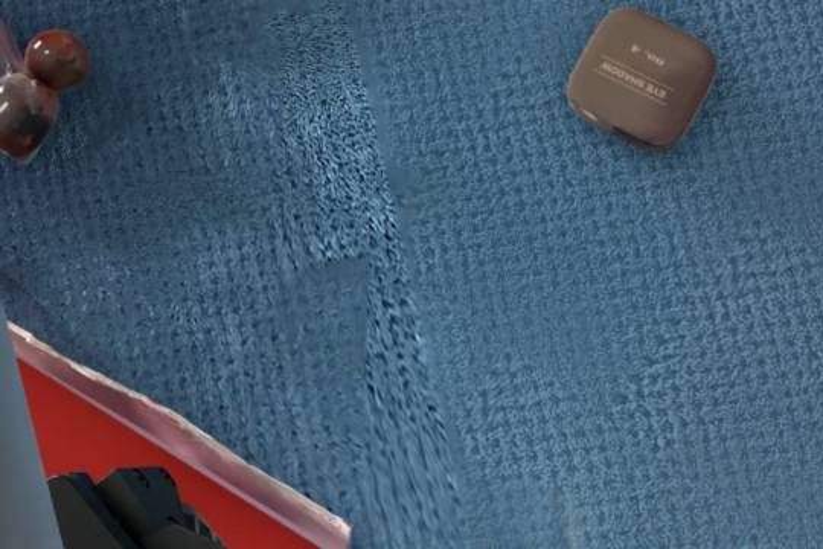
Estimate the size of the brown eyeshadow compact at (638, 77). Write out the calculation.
Real size ≈ 5.3 cm
Edge pixels: (583, 50), (699, 108)
Size in pixels = √((699 - 583)² + (108 - 50)²) = 130 px
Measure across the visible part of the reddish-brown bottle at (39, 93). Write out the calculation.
Real size ≈ 2.3 cm
Edge pixels: (10, 74), (57, 106)
Size in pixels = √((57 - 10)² + (106 - 74)²) = 57 px
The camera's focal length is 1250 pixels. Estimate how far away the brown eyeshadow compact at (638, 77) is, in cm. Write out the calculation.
Depth = focal length · real size / size in pixels = 1250 · 5.3 / 130 = 51.0 cm
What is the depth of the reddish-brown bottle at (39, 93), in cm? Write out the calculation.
Depth = focal length · real size / size in pixels = 1250 · 2.3 / 57 = 50.4 cm
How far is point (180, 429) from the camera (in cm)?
49.4
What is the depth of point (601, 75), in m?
0.515
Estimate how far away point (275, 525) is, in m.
0.517
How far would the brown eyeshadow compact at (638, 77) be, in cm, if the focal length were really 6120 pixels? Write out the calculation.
Depth = focal length · real size / size in pixels = 6120 · 5.3 / 130 = 249.5 cm
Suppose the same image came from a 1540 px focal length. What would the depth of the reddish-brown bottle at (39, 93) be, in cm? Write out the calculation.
Depth = focal length · real size / size in pixels = 1540 · 2.3 / 57 = 62.1 cm
